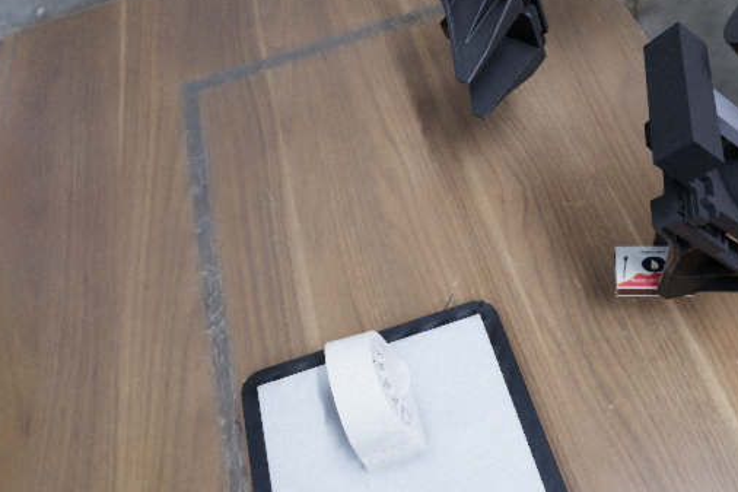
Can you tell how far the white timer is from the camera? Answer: ~54 cm
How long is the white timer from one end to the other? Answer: ~10 cm
